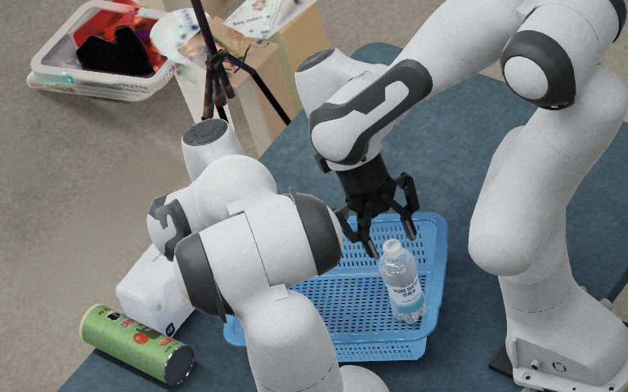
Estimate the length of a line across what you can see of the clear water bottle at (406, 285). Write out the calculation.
Physical size ≈ 5.1 cm
Endpoints: (388, 291), (419, 282)
Size in the image = √((419 − 388)² + (291 − 282)²) = 32 px
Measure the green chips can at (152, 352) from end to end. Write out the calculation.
Physical size ≈ 20.0 cm
Endpoints: (85, 318), (190, 371)
Size in the image = √((190 − 85)² + (371 − 318)²) = 118 px
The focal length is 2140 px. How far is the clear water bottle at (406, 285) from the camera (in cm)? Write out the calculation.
Distance from the camera = focal length × physical size ÷ size in the image = 2140 × 5.1 ÷ 32 = 341.1 cm
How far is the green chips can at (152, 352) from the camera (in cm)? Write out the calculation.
Distance from the camera = focal length × physical size ÷ size in the image = 2140 × 20.0 ÷ 118 = 362.7 cm
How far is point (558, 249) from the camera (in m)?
3.192
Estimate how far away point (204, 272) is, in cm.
268.2
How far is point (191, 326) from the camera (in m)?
3.576
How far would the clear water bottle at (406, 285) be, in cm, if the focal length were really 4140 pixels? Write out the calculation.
Distance from the camera = focal length × physical size ÷ size in the image = 4140 × 5.1 ÷ 32 = 659.8 cm
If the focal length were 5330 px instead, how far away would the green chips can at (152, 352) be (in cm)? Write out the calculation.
Distance from the camera = focal length × physical size ÷ size in the image = 5330 × 20.0 ÷ 118 = 903.4 cm
